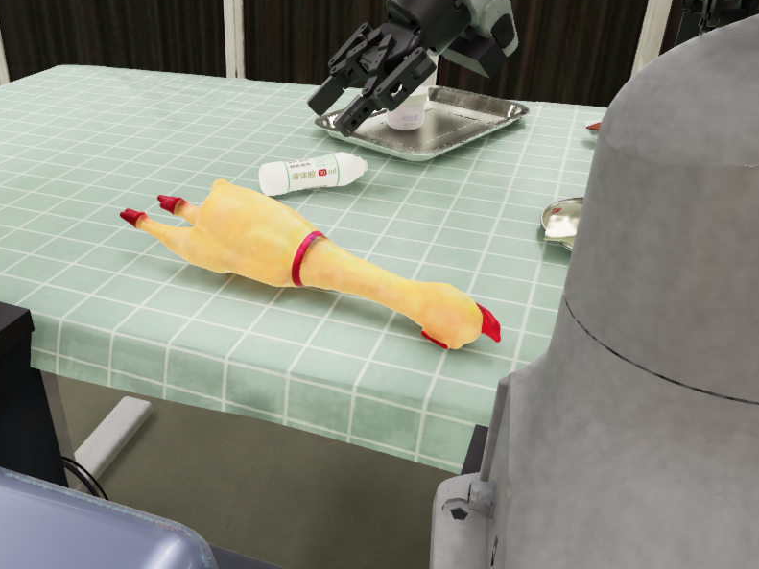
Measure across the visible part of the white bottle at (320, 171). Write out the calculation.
Actual size ~ 11.0 cm
Edge pixels: (259, 180), (361, 166)
Apparent size = sqrt((361 - 259)**2 + (180 - 166)**2) = 103 px
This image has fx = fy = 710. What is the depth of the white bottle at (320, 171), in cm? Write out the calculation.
Distance = focal length * actual size / apparent size = 710 * 11.0 / 103 = 75.8 cm
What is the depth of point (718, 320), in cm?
21.5
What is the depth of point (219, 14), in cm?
149.1
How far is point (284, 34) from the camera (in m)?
1.416
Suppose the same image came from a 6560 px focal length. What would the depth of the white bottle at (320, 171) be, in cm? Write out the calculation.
Distance = focal length * actual size / apparent size = 6560 * 11.0 / 103 = 700.6 cm
